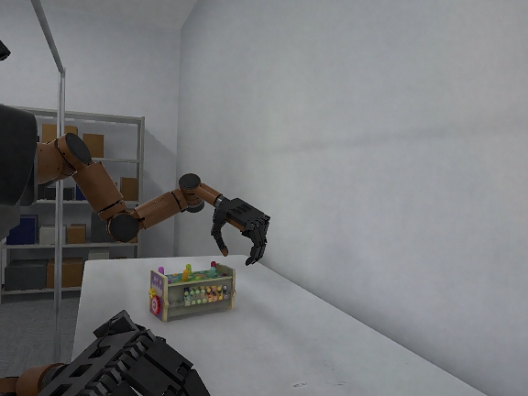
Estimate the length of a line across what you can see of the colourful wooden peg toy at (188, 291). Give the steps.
Actual span ~ 26.8 cm
Edges: (149, 296), (234, 287)
Span in the image = sqrt((234 - 149)**2 + (296 - 287)**2) = 85 px
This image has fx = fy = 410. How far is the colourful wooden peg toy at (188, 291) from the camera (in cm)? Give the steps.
Depth = focal length * actual span / span in the image = 410 * 26.8 / 85 = 129.3 cm
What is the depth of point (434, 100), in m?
1.084
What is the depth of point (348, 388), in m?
0.868
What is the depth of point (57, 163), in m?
1.278
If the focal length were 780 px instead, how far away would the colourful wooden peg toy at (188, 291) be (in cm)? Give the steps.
Depth = focal length * actual span / span in the image = 780 * 26.8 / 85 = 245.9 cm
